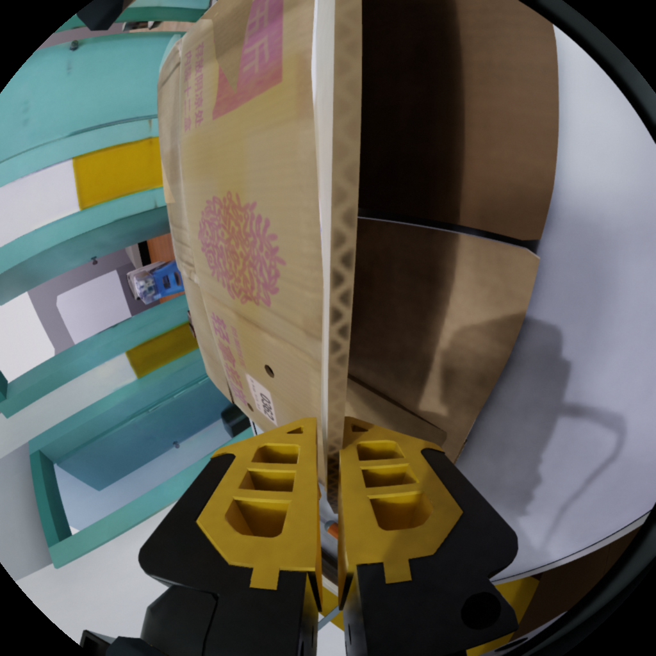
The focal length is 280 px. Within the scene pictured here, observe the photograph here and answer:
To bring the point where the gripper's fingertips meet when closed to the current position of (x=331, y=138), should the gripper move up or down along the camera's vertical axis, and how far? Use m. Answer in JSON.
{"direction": "up", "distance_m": 0.058}

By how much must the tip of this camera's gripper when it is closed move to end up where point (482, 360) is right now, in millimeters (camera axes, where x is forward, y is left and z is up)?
(14, -65, 19)

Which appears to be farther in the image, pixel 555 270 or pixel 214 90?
pixel 214 90

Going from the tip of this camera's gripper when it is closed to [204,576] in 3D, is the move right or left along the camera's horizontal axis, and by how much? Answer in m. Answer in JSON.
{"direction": "left", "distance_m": 0.016}

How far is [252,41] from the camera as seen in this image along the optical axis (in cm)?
10.3

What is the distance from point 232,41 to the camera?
0.112m

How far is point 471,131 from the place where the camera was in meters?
0.066

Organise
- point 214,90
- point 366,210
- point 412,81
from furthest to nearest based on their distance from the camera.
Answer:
point 214,90, point 366,210, point 412,81

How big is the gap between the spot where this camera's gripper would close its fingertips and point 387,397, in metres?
0.073

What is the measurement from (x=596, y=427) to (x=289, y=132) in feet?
0.661

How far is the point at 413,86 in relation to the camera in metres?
0.070

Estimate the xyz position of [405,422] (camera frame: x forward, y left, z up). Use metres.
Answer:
(0.149, -0.045, -0.054)

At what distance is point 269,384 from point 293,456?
192mm

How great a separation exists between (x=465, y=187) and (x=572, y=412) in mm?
103

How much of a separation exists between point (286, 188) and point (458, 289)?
100mm

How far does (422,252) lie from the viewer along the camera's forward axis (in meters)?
0.106

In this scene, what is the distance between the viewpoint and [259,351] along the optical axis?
0.238 meters

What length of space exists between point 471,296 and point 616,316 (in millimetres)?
61

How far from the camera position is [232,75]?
12.8 cm

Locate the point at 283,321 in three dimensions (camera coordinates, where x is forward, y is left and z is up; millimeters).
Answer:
(187, 30, 4)

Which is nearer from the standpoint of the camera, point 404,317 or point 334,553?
point 404,317

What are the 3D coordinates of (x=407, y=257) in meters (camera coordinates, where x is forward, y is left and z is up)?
(0.113, -0.034, 0.030)

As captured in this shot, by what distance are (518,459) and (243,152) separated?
0.246m

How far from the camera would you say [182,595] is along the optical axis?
0.064 feet

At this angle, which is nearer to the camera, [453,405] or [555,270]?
[555,270]

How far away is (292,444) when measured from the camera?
67 millimetres

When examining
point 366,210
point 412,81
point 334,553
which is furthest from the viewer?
point 334,553
